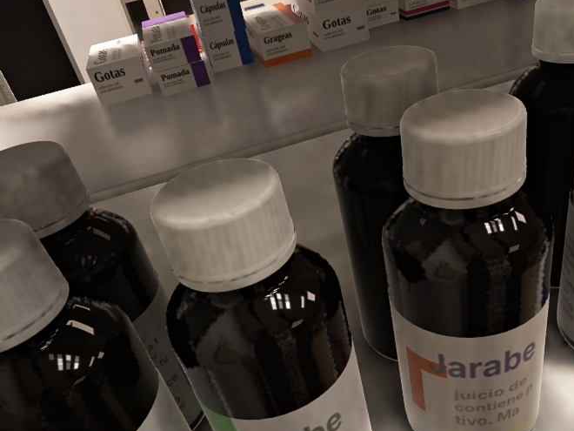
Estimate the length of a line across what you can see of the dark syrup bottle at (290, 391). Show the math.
True size ≈ 4.4 cm
Edges: (207, 420), (358, 369)
Apparent size = sqrt((358 - 207)^2 + (420 - 369)^2) = 159 px
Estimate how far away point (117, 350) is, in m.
0.139
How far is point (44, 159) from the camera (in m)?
0.159
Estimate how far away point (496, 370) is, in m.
0.160
